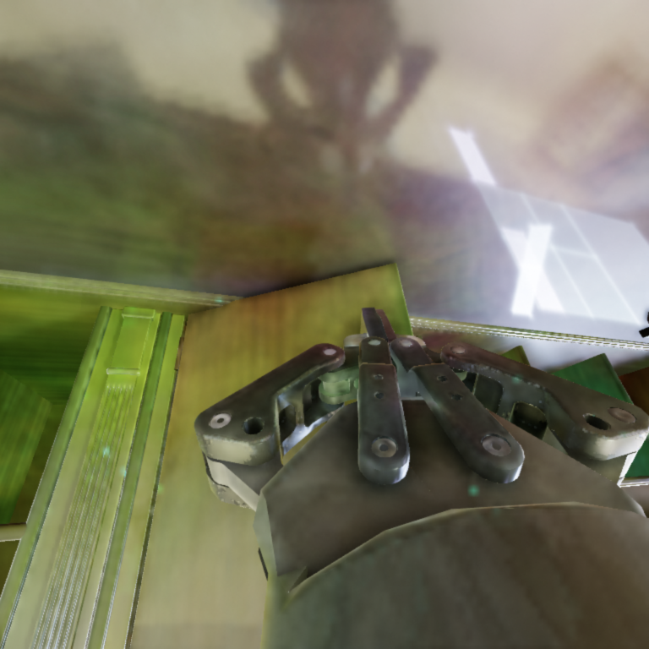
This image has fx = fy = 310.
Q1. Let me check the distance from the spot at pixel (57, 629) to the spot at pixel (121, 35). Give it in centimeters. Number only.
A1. 23.0

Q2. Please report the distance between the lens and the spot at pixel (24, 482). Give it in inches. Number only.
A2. 13.2

